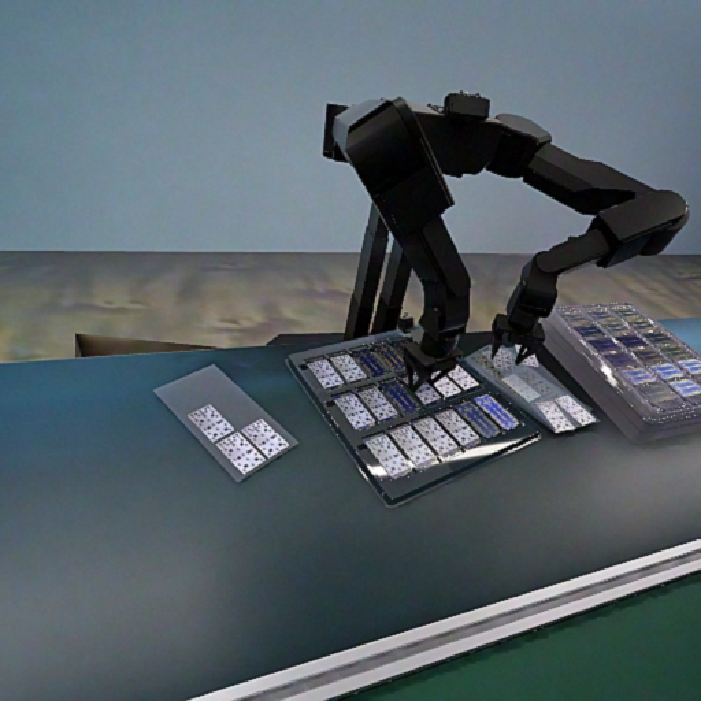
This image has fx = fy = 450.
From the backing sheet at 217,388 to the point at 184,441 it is 13.2 cm.
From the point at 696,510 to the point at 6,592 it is 106.1 cm.
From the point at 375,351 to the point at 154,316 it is 151.6 cm.
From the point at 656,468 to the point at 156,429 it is 92.8 cm.
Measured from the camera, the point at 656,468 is 87.3 cm away.
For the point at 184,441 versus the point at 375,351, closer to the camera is the point at 184,441.
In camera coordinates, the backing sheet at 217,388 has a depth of 84.6 cm.
